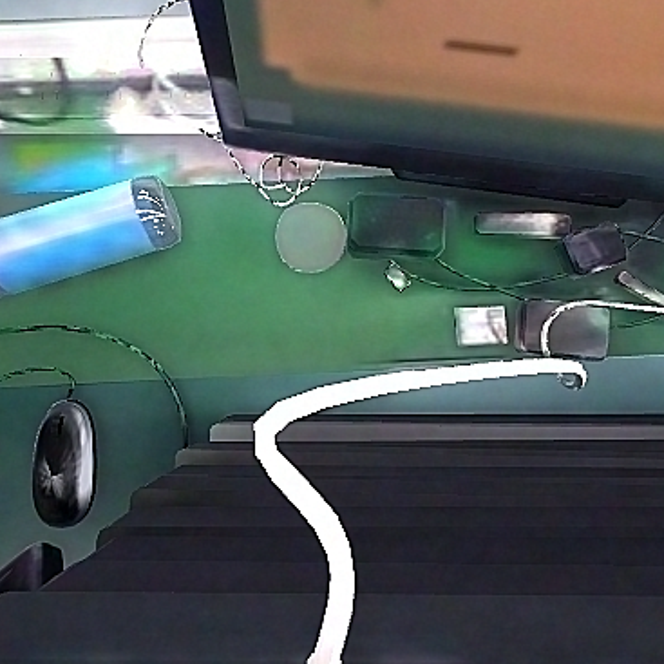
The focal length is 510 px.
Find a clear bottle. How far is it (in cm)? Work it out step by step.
Pixel: (94, 227)
Edge pixels: (40, 206), (62, 278)
Apparent size = √((62 - 40)² + (278 - 206)²) = 75 px
True size ≈ 5.9 cm
Distance = focal length × true size / apparent size = 510 × 5.9 / 75 = 40.1 cm
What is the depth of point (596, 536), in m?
0.175
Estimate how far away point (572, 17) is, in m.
0.250
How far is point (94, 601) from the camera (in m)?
0.109
